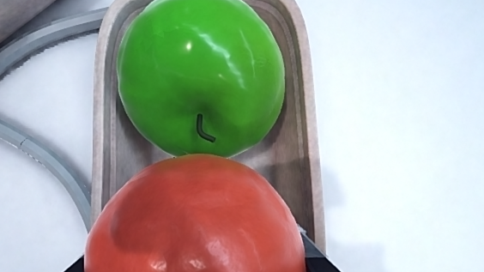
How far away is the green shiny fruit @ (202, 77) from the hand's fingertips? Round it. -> 7 cm
